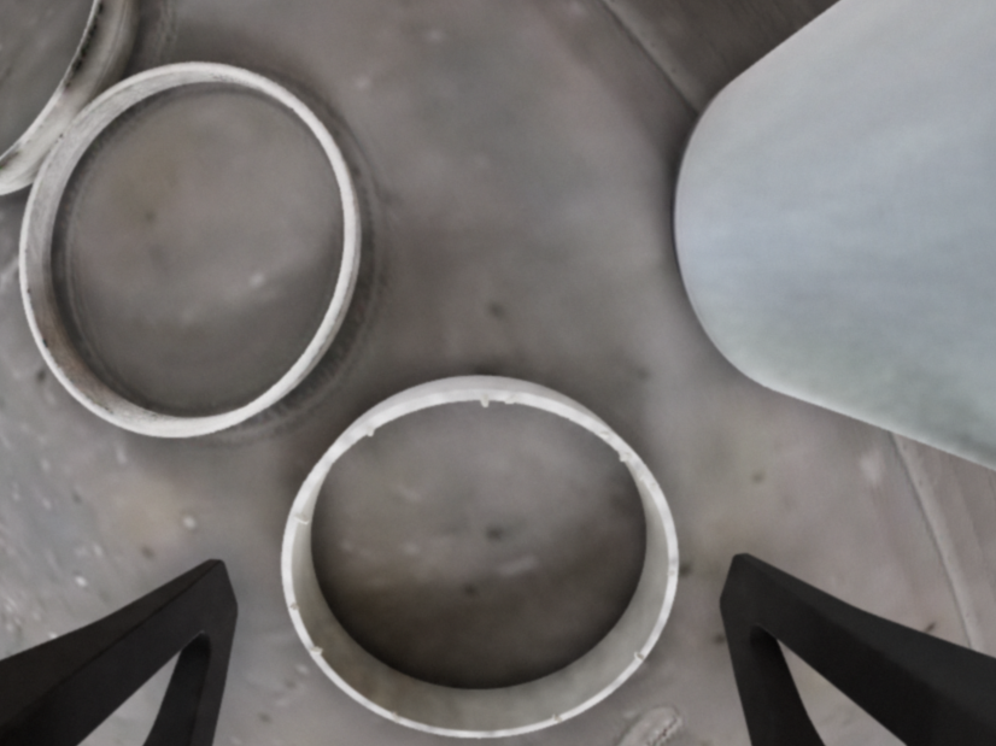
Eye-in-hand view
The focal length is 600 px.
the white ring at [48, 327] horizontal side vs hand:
Left
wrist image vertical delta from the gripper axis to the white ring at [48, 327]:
4.8 centimeters up
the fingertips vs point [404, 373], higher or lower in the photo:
Lower
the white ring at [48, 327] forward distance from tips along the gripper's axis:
2.0 centimeters
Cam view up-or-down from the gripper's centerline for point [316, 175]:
Up
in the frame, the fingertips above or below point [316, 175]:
Below
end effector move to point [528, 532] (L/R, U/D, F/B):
1.0 centimeters to the right; 0.3 centimeters up; 1.4 centimeters forward
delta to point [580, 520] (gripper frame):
2.1 centimeters to the right; 0.6 centimeters up; 1.5 centimeters forward
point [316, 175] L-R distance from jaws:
3.1 centimeters to the left
